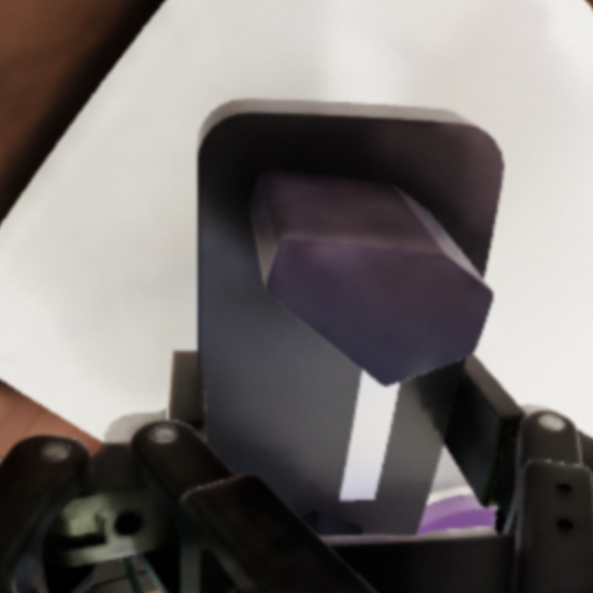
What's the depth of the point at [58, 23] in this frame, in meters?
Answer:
0.160
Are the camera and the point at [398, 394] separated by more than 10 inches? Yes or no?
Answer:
No.
